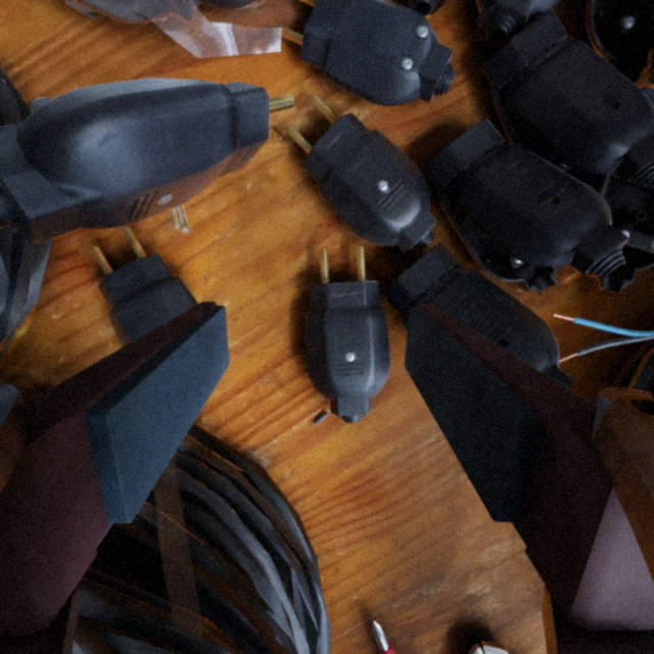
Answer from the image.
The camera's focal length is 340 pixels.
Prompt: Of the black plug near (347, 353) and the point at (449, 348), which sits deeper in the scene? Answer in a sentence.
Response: It would be the black plug near (347, 353).

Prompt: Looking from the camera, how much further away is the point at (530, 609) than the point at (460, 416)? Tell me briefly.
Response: Approximately 143 millimetres.

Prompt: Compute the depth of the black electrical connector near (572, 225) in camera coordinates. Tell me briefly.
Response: Roughly 134 millimetres.

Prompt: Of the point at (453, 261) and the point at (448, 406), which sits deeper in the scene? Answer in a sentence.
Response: The point at (453, 261) is farther.

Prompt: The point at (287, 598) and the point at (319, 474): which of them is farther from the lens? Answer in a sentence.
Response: The point at (319, 474) is farther.

